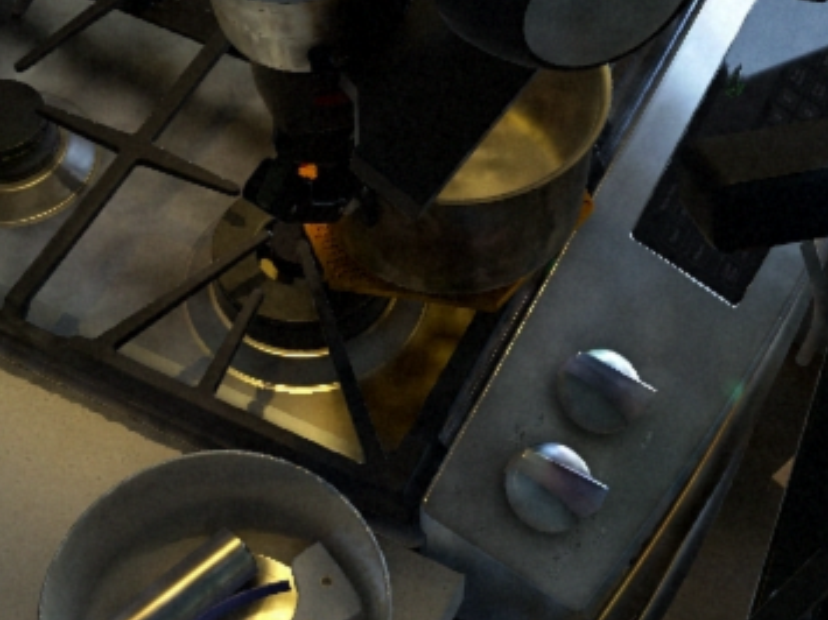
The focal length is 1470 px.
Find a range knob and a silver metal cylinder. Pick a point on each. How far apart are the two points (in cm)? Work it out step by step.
Range knob: at (612, 383), depth ≈ 83.8 cm
Silver metal cylinder: at (162, 604), depth ≈ 77.0 cm
Gap in the image plane ≈ 27.0 cm
Depth gap = 83.8 - 77.0 = 6.8 cm
Distance = √(gap in the image plane² + depth gap²) = √(27.0² + 6.8²) = 27.8 cm
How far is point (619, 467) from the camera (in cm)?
85.3
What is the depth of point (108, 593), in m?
0.797
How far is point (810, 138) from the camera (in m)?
0.543
